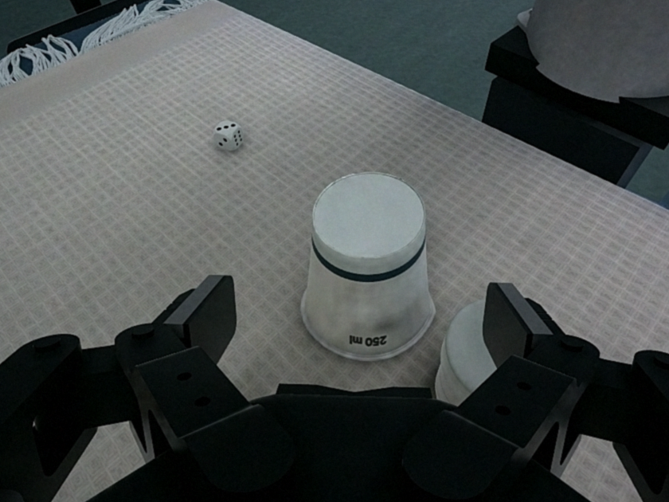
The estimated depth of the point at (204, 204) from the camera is 32cm.
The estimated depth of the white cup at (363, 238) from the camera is 18cm.
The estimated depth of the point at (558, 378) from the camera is 8cm.
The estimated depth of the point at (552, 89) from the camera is 37cm.
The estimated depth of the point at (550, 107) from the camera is 37cm.
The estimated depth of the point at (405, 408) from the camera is 8cm.
